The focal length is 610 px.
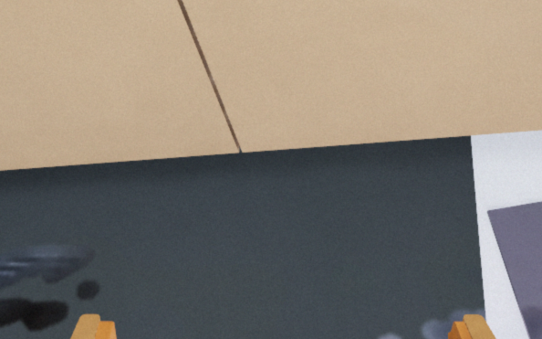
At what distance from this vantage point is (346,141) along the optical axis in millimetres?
703

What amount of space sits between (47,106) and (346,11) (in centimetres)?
32.6

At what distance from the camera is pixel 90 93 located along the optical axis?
1.984ft

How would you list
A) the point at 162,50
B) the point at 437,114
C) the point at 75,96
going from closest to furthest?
the point at 162,50
the point at 75,96
the point at 437,114

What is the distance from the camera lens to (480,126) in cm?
67.6

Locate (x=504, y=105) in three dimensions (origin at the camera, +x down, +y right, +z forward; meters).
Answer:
(-0.066, 0.239, 0.637)

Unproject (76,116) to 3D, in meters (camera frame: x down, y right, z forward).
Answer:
(-0.057, -0.209, 0.645)

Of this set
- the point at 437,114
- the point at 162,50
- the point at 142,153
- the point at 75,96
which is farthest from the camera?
the point at 142,153

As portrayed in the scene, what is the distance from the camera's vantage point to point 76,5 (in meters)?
0.486

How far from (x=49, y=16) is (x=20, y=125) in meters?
0.202

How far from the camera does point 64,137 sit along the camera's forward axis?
0.686m

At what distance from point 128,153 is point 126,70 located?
17.3cm

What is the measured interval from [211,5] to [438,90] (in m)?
0.251

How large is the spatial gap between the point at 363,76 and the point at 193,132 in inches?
8.06

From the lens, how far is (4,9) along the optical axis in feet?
1.606

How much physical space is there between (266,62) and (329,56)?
0.058 metres

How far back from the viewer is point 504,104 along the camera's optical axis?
0.636 meters

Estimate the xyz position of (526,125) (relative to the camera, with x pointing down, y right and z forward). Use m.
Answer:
(-0.048, 0.277, 0.676)

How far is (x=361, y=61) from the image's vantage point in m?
0.564

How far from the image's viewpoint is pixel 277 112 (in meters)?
0.644

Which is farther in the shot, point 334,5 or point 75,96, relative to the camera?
point 75,96

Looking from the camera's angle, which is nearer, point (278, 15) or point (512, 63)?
point (278, 15)

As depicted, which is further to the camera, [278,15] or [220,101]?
[220,101]
